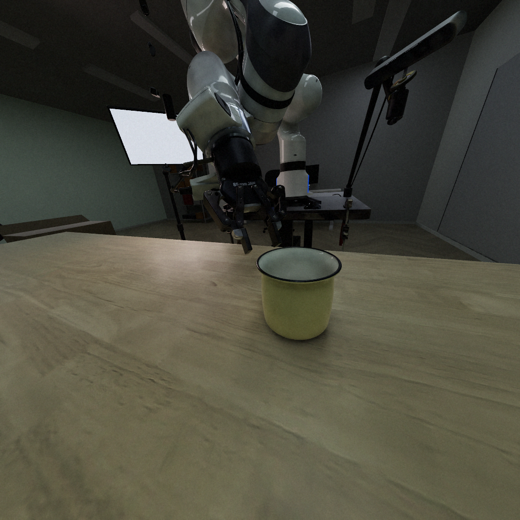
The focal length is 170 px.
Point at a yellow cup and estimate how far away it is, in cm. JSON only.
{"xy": [285, 280], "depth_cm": 15.6}
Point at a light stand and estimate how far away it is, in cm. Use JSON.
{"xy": [172, 200], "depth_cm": 93.5}
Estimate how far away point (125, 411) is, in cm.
14.2
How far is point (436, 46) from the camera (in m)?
0.33
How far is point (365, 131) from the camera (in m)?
0.61
